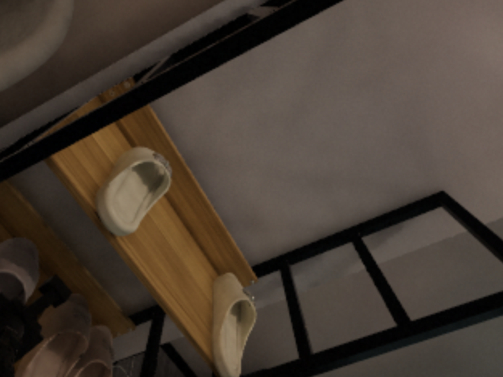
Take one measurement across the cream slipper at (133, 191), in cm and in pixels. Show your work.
Actual size ≈ 9.6 cm
Endpoints: (110, 173), (151, 206)
Size in pixels = √((151 - 110)² + (206 - 173)²) = 53 px
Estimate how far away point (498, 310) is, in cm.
54.8
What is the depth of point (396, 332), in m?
0.59
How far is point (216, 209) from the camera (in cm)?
83.5
